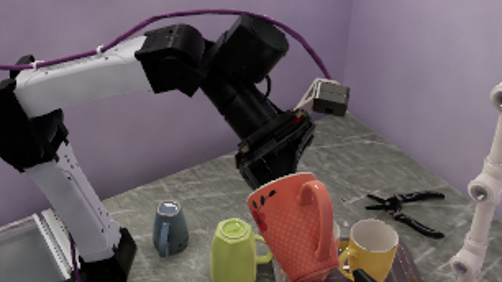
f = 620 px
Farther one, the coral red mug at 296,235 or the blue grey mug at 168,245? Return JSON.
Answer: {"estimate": "blue grey mug"}
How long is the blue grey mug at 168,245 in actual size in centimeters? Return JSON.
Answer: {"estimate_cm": 10.4}
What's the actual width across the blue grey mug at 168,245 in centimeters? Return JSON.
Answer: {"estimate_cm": 6.6}
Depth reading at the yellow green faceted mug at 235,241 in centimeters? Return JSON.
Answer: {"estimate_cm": 104.8}
